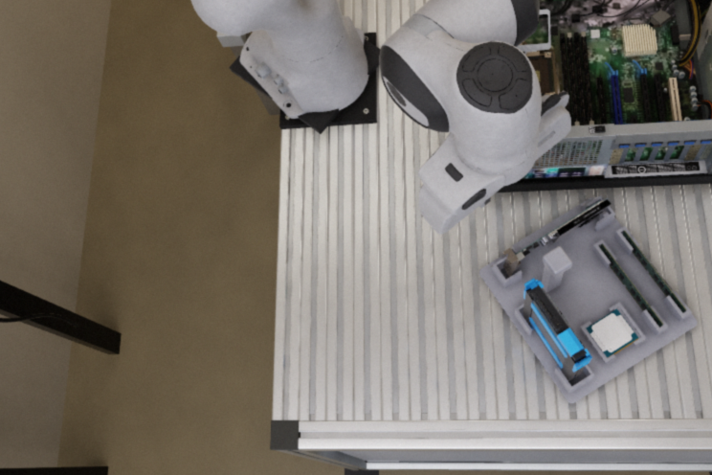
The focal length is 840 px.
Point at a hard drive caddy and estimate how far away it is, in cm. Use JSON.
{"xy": [546, 316], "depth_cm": 103.7}
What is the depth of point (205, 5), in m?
1.029
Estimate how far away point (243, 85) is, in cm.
238.3
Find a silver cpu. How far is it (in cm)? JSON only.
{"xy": [609, 340], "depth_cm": 115.2}
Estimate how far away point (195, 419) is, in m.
2.077
